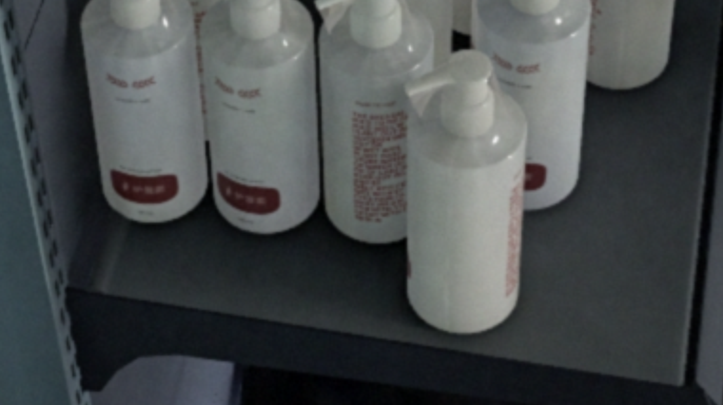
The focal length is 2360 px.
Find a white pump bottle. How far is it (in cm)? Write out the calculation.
Position in the image: (455, 289)
Edge pixels: (407, 192), (522, 190)
Size in the image = √((522 - 407)² + (192 - 190)²) = 115 px
True size ≈ 5.8 cm
Depth = focal length · true size / size in the image = 2360 · 5.8 / 115 = 119.0 cm
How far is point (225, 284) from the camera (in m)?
1.271
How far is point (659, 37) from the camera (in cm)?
133.5
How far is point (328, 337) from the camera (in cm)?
124.7
